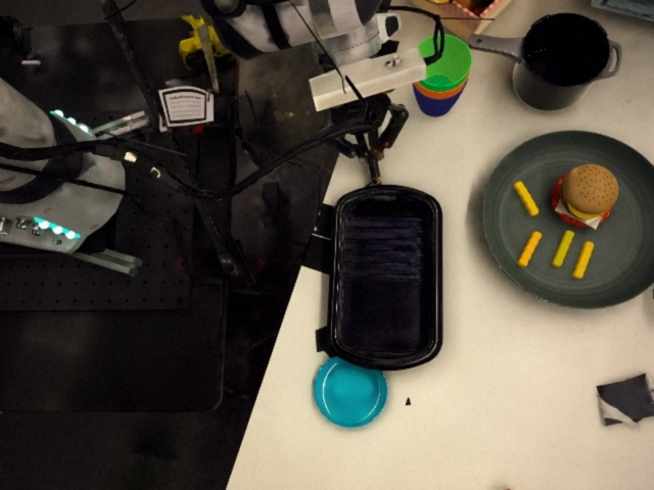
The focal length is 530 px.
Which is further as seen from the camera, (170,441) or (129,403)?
(170,441)

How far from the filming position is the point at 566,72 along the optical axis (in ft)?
2.595

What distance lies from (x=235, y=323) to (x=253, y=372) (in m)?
0.151

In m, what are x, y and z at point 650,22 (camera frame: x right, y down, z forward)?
(0.490, -0.337, 0.800)

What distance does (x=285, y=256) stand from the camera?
149.7 centimetres

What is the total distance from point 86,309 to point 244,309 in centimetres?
82.3

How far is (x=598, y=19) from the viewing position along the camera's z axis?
811 millimetres

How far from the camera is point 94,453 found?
1496mm

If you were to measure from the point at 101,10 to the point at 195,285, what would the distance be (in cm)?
154.5

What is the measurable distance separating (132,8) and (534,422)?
183.3 centimetres

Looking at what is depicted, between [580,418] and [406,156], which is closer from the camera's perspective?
[580,418]

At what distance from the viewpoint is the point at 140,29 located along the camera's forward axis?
851 millimetres

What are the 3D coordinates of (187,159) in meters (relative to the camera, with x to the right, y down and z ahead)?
(-0.205, -0.125, 0.774)

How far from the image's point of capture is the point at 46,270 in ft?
2.475

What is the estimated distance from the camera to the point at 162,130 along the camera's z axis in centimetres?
76.5

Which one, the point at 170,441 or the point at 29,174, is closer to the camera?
the point at 29,174

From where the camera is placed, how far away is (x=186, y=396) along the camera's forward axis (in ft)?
2.318
